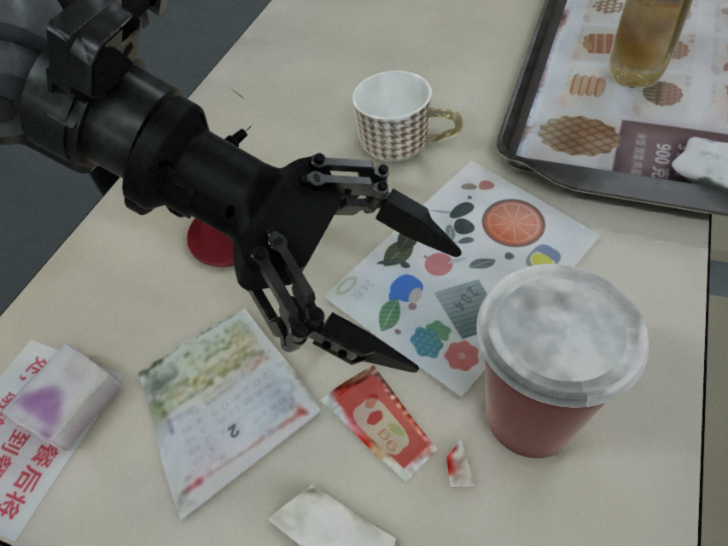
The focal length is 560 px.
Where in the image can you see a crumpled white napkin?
[700,159]

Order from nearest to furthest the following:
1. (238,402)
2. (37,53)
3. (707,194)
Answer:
(37,53) < (238,402) < (707,194)

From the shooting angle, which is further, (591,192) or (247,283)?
(591,192)

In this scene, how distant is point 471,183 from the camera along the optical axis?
55.8cm

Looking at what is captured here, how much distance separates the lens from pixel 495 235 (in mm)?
516

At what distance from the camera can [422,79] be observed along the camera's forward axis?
57.1 centimetres

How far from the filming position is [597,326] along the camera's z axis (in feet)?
1.03

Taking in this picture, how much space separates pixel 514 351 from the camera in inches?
12.17

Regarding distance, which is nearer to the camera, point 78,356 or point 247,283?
point 247,283

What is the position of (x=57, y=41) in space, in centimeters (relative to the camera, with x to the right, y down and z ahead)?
(-14.0, -10.6, 25.1)

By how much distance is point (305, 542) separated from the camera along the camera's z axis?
36.8 centimetres

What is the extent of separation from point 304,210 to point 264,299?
0.06 metres

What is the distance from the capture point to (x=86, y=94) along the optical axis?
0.28 meters

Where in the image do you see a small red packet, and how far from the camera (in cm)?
(381, 405), 42.2 cm

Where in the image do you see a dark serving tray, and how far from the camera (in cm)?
(529, 76), 64.7 cm

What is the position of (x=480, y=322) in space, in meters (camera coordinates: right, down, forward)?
(0.066, 0.028, 0.322)

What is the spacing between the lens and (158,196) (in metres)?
0.31

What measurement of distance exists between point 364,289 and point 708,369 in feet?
1.77

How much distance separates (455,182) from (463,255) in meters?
0.09

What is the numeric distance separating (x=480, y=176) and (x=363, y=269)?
0.16 metres
